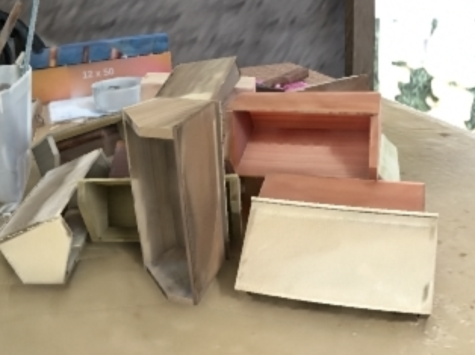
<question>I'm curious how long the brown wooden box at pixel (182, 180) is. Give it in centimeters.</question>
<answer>13.4cm.</answer>
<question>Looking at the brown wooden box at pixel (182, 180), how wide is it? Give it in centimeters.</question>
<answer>Best guess: 6.2cm.</answer>
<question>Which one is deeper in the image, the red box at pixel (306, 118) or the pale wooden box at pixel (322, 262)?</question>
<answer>the red box</answer>
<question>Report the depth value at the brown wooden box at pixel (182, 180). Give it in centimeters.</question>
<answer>It's roughly 24.7cm from the lens.</answer>
